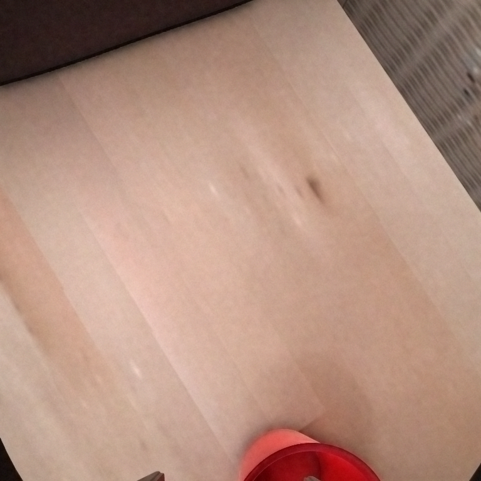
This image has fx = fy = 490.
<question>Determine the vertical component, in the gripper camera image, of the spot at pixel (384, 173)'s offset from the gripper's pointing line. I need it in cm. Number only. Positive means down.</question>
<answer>-3.6</answer>
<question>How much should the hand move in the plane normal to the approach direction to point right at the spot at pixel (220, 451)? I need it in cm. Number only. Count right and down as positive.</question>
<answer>[-1.1, 11.1]</answer>
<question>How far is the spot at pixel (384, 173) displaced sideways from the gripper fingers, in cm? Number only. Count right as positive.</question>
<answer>9.8</answer>
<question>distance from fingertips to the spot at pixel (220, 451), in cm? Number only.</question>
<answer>16.0</answer>
